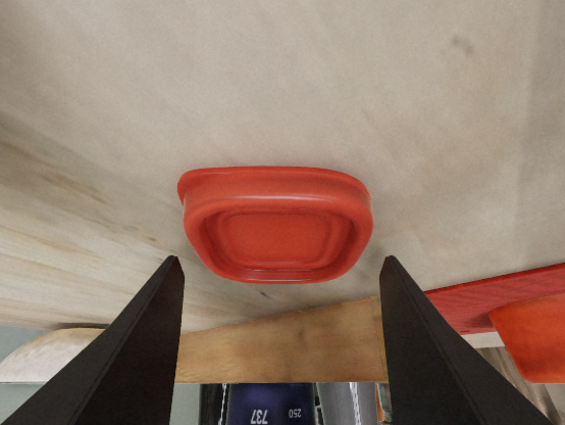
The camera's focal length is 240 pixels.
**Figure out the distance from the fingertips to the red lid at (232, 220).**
25 millimetres

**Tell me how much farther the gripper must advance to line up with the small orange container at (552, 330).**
21 millimetres

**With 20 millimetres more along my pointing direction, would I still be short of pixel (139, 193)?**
no

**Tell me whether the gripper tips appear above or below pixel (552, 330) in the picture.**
above

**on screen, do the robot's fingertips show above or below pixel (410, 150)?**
below

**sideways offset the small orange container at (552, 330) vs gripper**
171 millimetres to the right

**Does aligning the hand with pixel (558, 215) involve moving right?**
yes

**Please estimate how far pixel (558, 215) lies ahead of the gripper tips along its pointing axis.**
13 millimetres

